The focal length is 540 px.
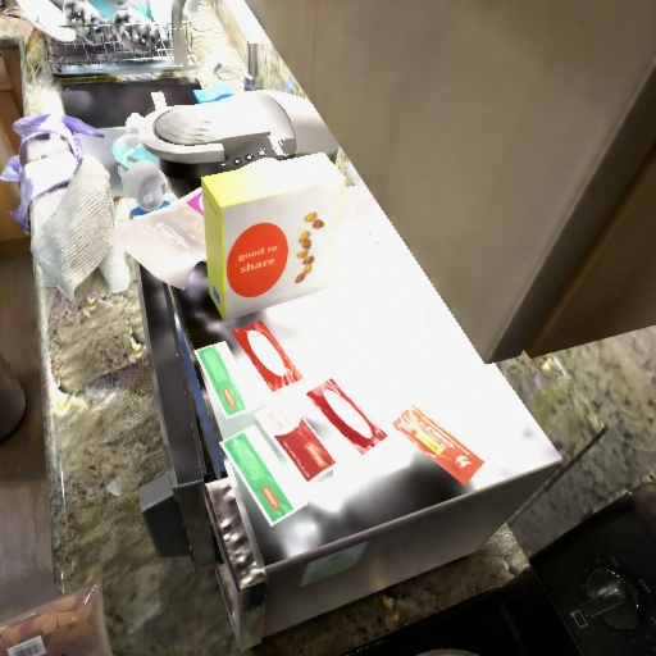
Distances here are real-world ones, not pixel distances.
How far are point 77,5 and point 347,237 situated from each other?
1.198m

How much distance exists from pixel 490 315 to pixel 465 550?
57.9 centimetres

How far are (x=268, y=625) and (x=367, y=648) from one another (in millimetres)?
114

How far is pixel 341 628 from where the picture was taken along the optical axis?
67.3cm

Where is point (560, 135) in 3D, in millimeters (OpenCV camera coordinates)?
(69, -57, 161)

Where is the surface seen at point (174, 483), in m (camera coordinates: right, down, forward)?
(-0.133, 0.135, 0.470)

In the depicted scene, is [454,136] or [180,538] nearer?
[454,136]

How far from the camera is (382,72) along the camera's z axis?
0.829ft

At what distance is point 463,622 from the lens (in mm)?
640

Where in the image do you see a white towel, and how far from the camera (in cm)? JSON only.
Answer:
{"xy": [64, 269], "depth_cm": 91.5}

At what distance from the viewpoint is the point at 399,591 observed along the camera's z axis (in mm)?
709

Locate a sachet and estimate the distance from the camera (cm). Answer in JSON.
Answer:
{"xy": [299, 436], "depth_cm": 50.6}

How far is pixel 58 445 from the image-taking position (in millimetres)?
786

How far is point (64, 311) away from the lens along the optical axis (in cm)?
94.4

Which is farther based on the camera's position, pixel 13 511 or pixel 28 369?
pixel 28 369

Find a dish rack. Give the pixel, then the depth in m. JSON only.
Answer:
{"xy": [115, 63], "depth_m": 1.527}

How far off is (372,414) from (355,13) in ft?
1.201

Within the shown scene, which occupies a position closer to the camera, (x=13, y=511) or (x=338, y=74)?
(x=338, y=74)

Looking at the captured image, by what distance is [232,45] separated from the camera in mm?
1694

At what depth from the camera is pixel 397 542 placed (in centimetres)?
52.6
